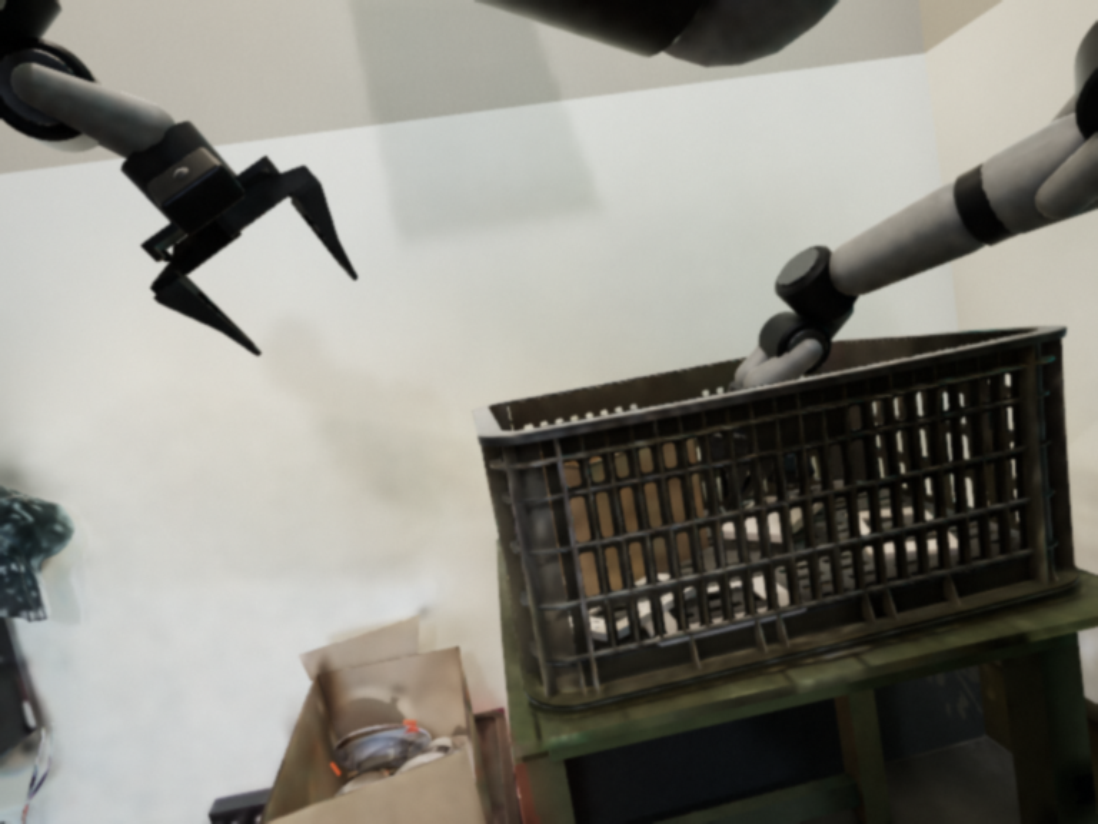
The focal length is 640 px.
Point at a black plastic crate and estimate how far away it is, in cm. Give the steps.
Pixel: (1027, 544)
Edges: (503, 562), (1067, 456)
Size in the image = √((1067 - 503)² + (562 - 456)²) = 574 px
Physical size ≈ 45.6 cm
Distance = focal length × physical size / size in the image = 640 × 45.6 / 574 = 50.8 cm
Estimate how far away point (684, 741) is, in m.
1.02
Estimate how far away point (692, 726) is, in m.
0.51
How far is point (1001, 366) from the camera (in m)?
0.48
